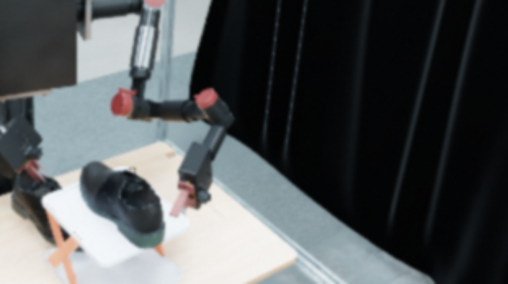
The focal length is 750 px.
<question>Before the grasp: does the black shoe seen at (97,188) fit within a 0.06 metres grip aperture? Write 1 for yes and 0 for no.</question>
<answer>0</answer>
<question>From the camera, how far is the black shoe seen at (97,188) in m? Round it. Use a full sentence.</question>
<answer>Looking through the camera, the black shoe seen at (97,188) is about 1.7 metres away.</answer>
